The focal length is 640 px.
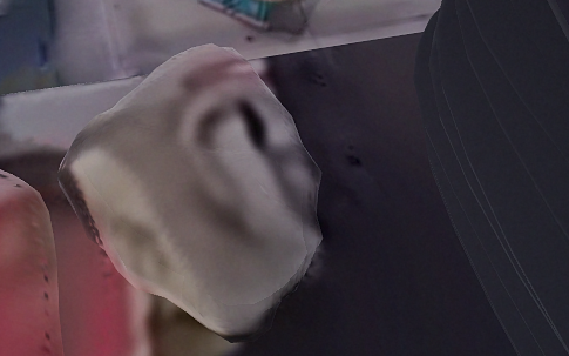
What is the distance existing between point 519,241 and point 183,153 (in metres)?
0.07

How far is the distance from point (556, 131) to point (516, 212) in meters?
0.01

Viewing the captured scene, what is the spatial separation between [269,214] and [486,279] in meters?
0.05

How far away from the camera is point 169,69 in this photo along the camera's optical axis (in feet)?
0.52

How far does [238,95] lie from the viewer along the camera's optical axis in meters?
0.15

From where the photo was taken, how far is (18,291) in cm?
9.4

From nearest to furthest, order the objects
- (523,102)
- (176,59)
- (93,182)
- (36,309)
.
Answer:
(36,309)
(523,102)
(93,182)
(176,59)

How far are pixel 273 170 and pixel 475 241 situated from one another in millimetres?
45

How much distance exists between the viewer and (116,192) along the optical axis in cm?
13.3

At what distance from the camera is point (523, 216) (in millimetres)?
113

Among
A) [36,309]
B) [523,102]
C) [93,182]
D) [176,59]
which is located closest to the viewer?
[36,309]

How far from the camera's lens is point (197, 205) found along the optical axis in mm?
131

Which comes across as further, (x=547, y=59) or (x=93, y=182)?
(x=93, y=182)

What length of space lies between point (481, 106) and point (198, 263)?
0.06m

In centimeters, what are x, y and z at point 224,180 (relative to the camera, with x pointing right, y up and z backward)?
(-1.2, 0.0, -13.0)

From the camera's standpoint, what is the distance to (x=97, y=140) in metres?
0.14

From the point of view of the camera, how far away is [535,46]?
0.12 metres

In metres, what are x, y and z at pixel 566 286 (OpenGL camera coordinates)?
(0.045, -0.017, -0.104)

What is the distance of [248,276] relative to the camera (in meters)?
0.12

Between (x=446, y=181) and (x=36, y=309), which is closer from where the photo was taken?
(x=36, y=309)

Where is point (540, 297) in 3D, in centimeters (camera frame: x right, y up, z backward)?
(4.2, -2.0, -10.8)

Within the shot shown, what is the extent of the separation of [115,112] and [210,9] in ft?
4.29

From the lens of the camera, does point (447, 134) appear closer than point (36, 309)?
No
